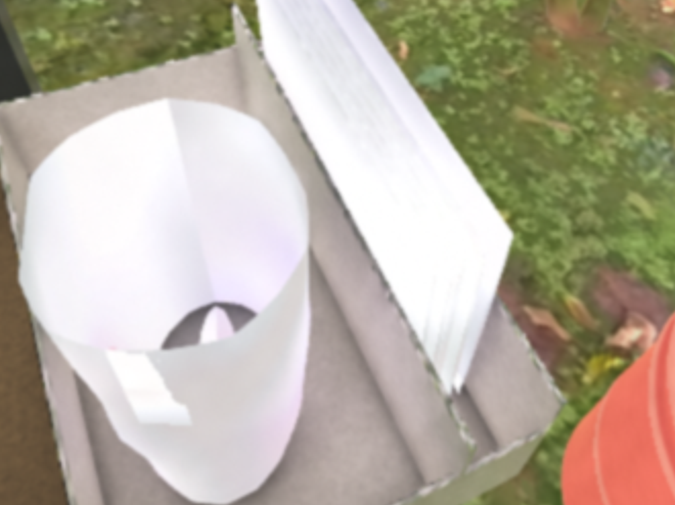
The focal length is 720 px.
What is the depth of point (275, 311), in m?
0.219
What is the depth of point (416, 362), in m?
0.280
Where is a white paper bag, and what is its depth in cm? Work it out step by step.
Pixel: (138, 244)
Edge pixels: (86, 128), (294, 428)
Size in the image = sqrt((294 - 86)^2 + (428 - 128)^2) = 365 px
Real size ≈ 14.6 cm
Depth = focal length * real size / size in the image = 720 * 14.6 / 365 = 28.8 cm
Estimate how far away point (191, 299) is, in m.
0.361
